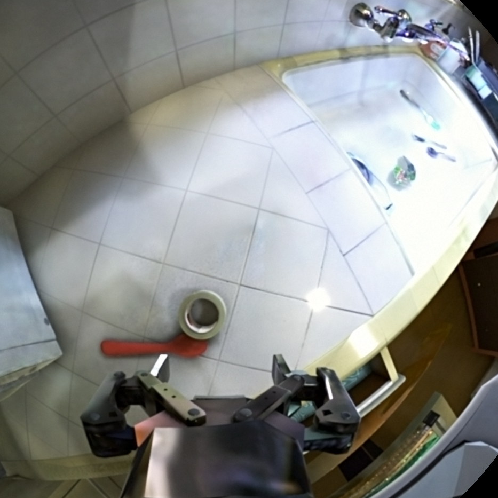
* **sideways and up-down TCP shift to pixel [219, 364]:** 0.3 cm to the left, 5.6 cm down
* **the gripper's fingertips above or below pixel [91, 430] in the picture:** Above
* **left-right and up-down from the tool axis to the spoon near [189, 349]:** 4.1 cm to the left, 3.0 cm down
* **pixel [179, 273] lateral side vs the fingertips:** Left
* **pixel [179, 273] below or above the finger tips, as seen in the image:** Above
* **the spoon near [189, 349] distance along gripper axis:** 9.5 cm
